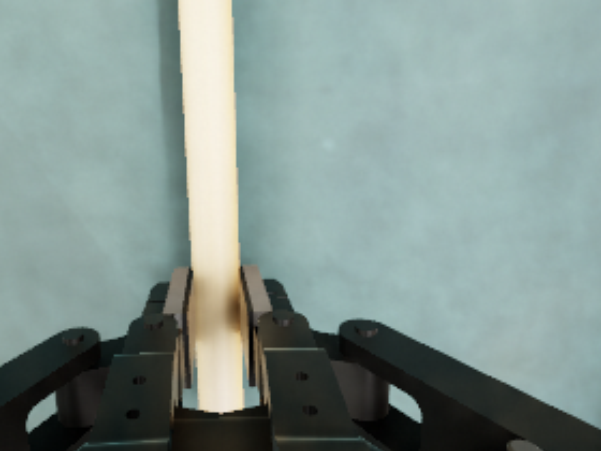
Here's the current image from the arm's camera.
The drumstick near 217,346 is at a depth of 14.8 centimetres.
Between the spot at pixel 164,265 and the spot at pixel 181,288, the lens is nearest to the spot at pixel 181,288.
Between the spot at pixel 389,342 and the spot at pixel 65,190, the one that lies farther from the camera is the spot at pixel 65,190.
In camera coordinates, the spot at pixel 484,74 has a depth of 17.3 centimetres.
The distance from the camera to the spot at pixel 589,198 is 19.7 centimetres.
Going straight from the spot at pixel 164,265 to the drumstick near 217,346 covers 3.9 centimetres.
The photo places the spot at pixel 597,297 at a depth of 21.0 centimetres.
